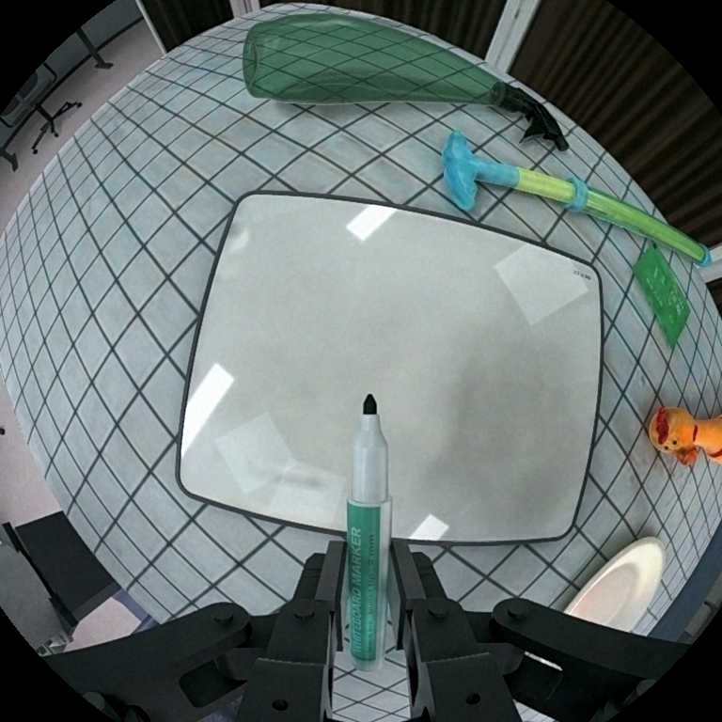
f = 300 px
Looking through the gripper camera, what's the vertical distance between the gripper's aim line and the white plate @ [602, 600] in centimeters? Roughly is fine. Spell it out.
down by sixteen centimetres
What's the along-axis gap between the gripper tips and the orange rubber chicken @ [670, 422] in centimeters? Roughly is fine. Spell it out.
six centimetres
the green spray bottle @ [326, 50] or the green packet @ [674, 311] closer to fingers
the green spray bottle
